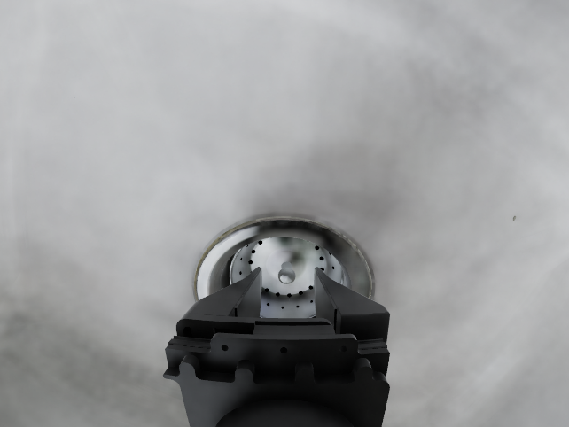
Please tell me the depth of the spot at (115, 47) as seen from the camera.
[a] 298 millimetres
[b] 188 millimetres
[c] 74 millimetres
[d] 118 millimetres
d
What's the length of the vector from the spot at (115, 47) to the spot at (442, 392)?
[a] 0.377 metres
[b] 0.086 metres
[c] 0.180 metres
a
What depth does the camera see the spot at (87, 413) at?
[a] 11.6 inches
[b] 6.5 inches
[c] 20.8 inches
b
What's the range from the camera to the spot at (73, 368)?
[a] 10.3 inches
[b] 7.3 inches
b
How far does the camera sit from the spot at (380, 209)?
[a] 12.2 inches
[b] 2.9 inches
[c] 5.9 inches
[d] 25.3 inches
c
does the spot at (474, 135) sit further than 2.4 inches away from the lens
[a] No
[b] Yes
b
